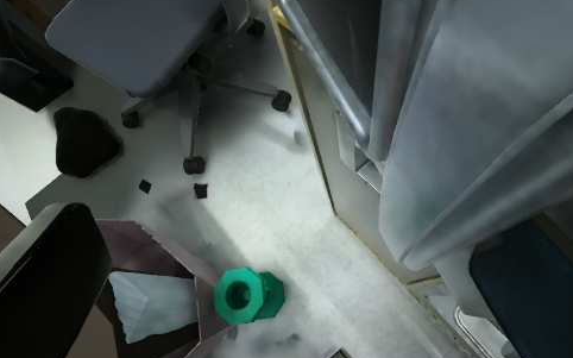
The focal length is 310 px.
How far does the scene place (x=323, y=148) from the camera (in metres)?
0.471

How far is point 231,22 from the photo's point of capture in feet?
2.524

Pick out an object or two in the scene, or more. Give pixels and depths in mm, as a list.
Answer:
- black bag (74, 145): 1143 mm
- green stand (239, 301): 766 mm
- chair (137, 29): 783 mm

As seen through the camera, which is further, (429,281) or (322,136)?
(429,281)

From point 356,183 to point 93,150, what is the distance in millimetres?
1069

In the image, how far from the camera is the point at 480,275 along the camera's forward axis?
6.9cm

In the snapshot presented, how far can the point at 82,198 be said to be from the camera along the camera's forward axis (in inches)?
46.30

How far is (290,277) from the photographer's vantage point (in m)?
0.907

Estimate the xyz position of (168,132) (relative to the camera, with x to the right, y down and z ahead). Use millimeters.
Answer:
(-464, -181, 1197)

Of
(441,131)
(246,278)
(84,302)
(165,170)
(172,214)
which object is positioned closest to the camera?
(441,131)

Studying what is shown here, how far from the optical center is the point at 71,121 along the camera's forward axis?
3.900ft

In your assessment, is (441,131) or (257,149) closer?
(441,131)

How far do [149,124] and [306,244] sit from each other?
802 millimetres

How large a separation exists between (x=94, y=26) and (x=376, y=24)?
3.210 ft

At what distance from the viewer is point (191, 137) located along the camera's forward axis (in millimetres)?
1032

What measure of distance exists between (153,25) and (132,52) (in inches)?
3.55

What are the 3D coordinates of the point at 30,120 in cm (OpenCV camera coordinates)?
(-117.5, -26.6, 139.5)

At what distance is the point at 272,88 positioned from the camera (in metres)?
1.042
